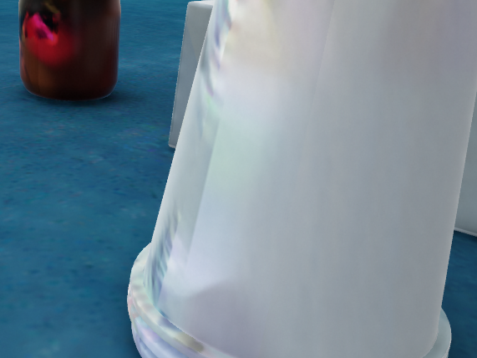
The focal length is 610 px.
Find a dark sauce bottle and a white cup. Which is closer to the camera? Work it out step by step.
Dark sauce bottle: pixel (76, 50), depth ~ 30.9 cm
White cup: pixel (236, 279), depth ~ 11.6 cm
Depths: 11.6 < 30.9
Closer to the camera: white cup
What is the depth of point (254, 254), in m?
0.113
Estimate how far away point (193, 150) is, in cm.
12.0
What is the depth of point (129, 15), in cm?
64.2
